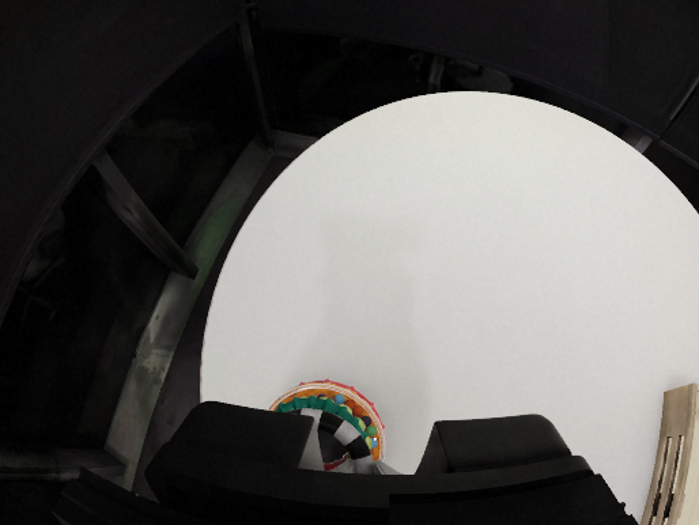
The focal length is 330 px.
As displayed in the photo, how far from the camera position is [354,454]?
0.13 m

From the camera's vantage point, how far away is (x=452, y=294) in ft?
1.08

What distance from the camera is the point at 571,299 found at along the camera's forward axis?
1.049ft

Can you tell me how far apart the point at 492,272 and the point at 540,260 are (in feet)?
0.23

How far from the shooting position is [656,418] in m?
0.24

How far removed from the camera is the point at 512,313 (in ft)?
1.04

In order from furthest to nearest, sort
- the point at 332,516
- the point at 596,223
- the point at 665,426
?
the point at 596,223
the point at 665,426
the point at 332,516

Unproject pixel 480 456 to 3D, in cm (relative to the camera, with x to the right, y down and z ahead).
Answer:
(1.7, 2.6, 3.5)

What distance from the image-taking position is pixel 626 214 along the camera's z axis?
1.248 ft

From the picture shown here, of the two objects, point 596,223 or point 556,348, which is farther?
point 596,223

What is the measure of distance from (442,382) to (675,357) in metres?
0.35

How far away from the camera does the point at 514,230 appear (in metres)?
0.36

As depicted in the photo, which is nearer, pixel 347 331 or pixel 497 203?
pixel 347 331

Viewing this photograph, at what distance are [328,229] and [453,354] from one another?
0.19 meters

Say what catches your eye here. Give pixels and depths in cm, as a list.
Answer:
- wooden crate (692, 408): 19.1 cm

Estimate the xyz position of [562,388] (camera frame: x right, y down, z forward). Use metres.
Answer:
(0.220, 0.135, 0.274)

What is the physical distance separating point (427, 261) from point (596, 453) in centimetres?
29.4

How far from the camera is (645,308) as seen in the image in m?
0.31
